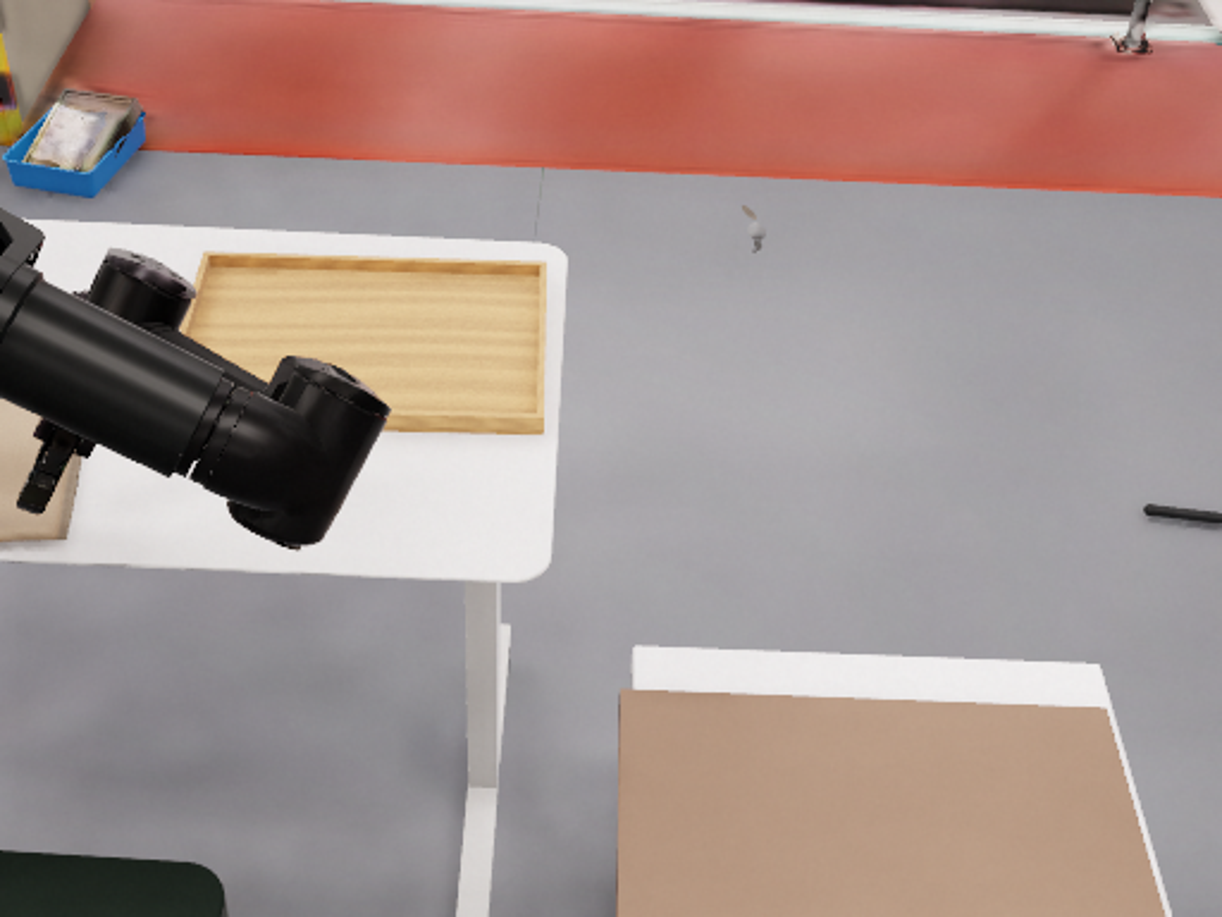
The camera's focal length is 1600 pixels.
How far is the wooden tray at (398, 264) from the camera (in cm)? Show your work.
Actual size ≈ 40.1 cm
Edges: (210, 259), (539, 268)
Size in the image = sqrt((539 - 210)^2 + (268 - 259)^2) = 329 px
Depth = focal length * actual size / size in the image = 1600 * 40.1 / 329 = 195.0 cm
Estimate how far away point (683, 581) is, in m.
2.708
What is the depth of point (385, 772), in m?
2.379
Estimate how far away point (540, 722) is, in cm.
246.4
